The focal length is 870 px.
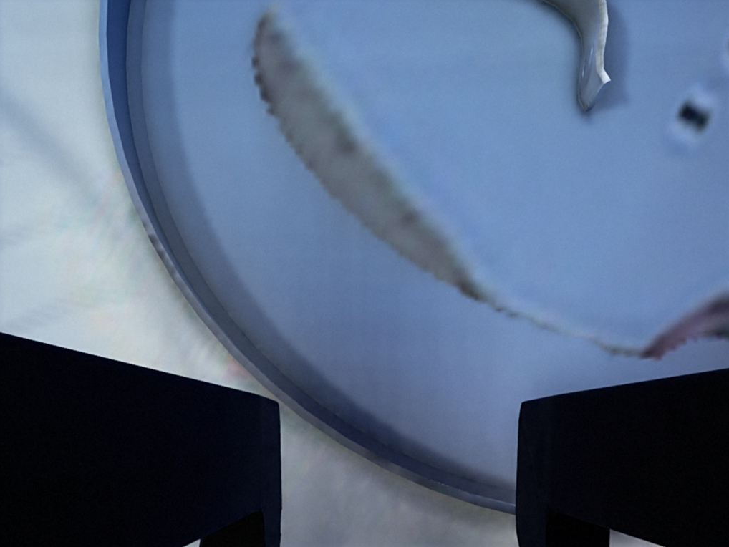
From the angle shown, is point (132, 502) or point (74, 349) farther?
point (74, 349)

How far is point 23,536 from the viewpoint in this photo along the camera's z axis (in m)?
0.029

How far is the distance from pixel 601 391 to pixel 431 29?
13.8 centimetres

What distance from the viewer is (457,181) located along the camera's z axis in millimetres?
179

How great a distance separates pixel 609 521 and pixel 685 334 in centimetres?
12.2

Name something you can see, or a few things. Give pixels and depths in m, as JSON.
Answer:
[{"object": "bent metal bracket", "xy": [581, 9], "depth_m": 0.178}]

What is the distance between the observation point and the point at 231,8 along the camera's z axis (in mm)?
187

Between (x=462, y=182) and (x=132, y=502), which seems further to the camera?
(x=462, y=182)

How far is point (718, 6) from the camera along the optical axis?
187 millimetres

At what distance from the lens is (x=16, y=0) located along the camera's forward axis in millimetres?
190

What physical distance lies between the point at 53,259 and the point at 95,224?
1.1 centimetres

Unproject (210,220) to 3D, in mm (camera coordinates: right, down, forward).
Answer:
(-31, -11, 177)

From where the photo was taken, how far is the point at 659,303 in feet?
0.571

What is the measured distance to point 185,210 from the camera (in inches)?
7.00

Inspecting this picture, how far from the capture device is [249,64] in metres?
0.184

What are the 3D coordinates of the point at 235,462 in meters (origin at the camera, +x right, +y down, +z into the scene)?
(-0.009, 0.014, 0.064)

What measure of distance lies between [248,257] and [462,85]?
0.057 metres

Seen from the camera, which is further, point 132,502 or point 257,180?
point 257,180
